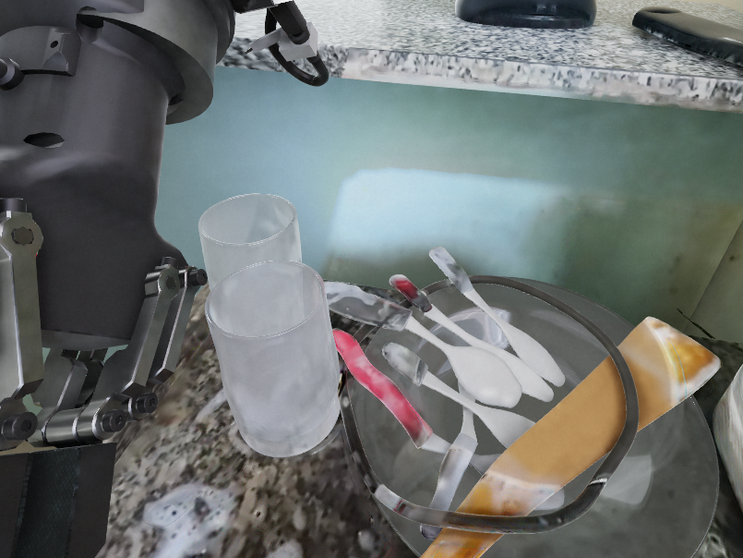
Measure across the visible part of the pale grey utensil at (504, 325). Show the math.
True span ~ 14.9 cm
Edge pixels: (430, 250), (562, 384)
Span in the image = sqrt((562 - 430)**2 + (384 - 250)**2) = 188 px
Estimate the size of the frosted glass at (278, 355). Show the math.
True span ~ 12.5 cm
Edge pixels: (255, 263), (303, 452)
Span in the image = sqrt((303 - 255)**2 + (452 - 263)**2) = 195 px
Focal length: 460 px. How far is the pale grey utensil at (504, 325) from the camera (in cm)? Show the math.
Depth = focal length * true span / span in the image = 460 * 14.9 / 188 = 36.5 cm
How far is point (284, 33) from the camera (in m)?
0.225
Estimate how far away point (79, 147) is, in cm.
13.3
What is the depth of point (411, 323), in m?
0.348
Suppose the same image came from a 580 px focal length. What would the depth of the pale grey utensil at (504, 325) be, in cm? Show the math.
Depth = focal length * true span / span in the image = 580 * 14.9 / 188 = 46.0 cm
